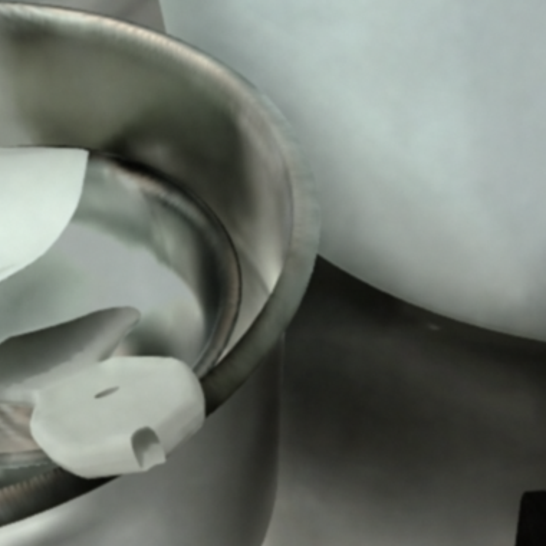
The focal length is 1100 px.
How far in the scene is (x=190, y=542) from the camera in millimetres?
262

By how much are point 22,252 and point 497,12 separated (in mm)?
137

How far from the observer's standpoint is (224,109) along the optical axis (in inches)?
12.23

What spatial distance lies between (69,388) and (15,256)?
79mm

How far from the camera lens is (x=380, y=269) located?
360mm

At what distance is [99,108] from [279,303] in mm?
135

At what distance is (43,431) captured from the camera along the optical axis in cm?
19.2

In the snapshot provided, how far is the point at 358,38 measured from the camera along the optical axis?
0.976 ft

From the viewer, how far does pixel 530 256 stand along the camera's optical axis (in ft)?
1.057

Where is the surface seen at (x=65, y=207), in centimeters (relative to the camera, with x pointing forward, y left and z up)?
(30.9, 5.8, 1.8)

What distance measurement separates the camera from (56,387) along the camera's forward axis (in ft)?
0.762

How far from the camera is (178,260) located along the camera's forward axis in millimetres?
354

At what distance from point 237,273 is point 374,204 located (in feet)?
0.161

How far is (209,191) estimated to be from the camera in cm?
34.0

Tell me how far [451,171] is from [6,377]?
14.6 centimetres

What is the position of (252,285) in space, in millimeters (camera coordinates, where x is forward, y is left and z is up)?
(338, 6, -4)

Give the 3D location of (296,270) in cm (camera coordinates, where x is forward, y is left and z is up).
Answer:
(25.0, -0.5, 0.0)
